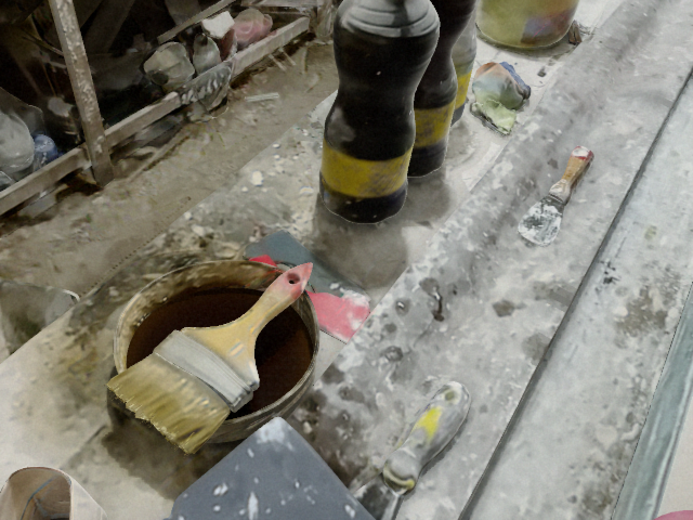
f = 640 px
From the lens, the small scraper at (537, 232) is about 73.2 cm away.
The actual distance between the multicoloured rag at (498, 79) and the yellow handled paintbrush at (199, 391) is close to 62.4 cm.
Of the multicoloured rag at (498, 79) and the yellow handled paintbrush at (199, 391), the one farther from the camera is the multicoloured rag.
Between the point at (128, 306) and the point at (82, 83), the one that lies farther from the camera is the point at (82, 83).
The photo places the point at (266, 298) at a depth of 58.1 cm.
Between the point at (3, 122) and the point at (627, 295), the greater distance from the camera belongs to the point at (3, 122).
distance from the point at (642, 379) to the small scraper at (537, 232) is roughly 19.7 cm
